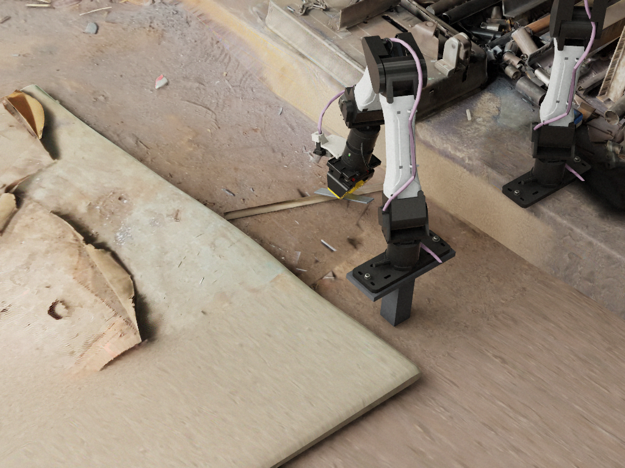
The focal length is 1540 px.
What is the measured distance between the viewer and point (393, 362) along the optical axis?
288.7 centimetres

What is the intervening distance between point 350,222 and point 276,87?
448mm

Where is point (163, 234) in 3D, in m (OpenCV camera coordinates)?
(-0.300, 0.001, 3.099)

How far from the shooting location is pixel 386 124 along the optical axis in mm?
2838

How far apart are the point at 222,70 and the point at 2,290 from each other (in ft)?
2.786

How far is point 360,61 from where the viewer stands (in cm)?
329.1

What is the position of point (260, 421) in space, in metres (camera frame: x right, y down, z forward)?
(-0.094, 0.339, 2.776)

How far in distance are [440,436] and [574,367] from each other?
0.323m

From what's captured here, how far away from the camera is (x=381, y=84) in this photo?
277.1 cm

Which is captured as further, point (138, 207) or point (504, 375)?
point (138, 207)

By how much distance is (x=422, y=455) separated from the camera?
109.80 inches

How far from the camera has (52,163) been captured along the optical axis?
3237 millimetres

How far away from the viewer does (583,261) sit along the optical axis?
3067 mm

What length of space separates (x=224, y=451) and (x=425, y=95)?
0.941 meters

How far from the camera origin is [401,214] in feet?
9.369

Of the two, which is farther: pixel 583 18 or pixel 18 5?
pixel 18 5

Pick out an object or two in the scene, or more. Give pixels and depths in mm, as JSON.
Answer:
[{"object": "metal pipe", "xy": [616, 113], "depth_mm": 3210}, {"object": "long thin brown bar", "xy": [314, 198], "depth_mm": 3283}]
